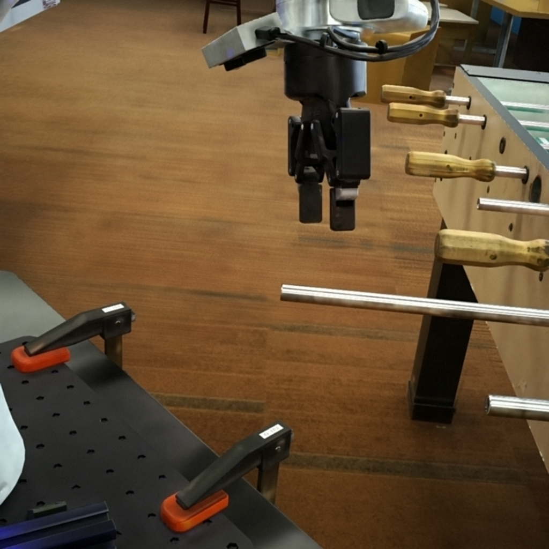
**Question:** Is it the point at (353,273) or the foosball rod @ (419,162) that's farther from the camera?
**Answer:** The point at (353,273) is further.

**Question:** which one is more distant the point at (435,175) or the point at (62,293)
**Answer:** My answer is the point at (62,293).

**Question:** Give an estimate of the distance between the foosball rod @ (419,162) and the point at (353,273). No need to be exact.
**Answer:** They're about 5 feet apart.

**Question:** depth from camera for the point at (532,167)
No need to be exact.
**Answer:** I'd estimate 4 feet.

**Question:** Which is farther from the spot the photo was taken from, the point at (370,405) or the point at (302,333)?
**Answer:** Looks like the point at (302,333).

